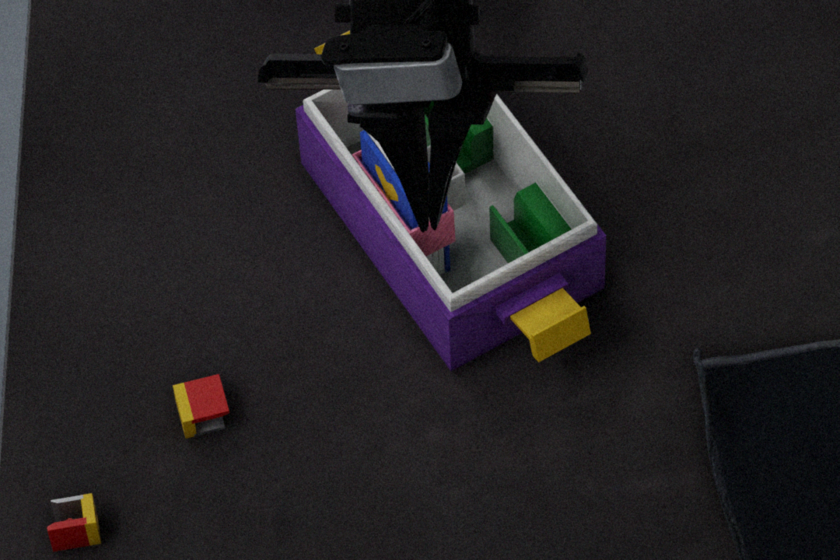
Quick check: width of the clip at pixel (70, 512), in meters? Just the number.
0.03
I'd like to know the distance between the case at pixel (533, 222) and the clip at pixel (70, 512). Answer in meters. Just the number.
0.32
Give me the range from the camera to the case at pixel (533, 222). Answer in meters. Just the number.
1.95
